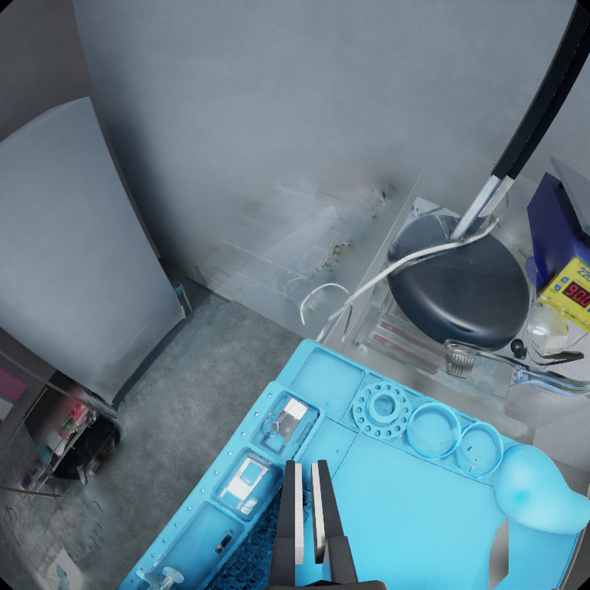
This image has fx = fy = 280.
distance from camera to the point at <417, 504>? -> 0.128 metres.
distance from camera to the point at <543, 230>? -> 0.238 metres.
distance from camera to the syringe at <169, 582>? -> 0.091 metres.
